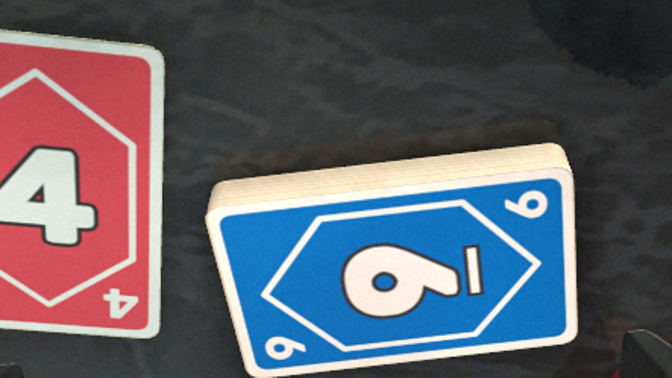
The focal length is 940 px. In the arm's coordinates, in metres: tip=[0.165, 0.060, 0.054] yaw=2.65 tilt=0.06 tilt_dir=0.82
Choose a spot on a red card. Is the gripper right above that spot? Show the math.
Red card: pixel (73, 146)
Spot straight below the gripper: (344, 14)
Offset right in the picture ~ -0.064 m
Offset up in the picture ~ -0.031 m
Picture right, in the arm's axes = (cos(yaw), sin(yaw)) = (cos(2.65), sin(2.65)) = (-0.882, 0.472)
Picture up, in the arm's axes = (-sin(yaw), cos(yaw)) = (-0.472, -0.882)
Move = offset right * picture right + offset up * picture up = -0.064 * (-0.882, 0.472) + (-0.031) * (-0.472, -0.882) = (0.071, -0.003) m
Goal = tip + move = (0.165, 0.060) + (0.071, -0.003) = (0.236, 0.057) m
Distance to move = sqrt(0.071**2 + (-0.003)**2) = 0.071 m
Lined up (within 0.02 m)? 0.071 >= 0.02, so no
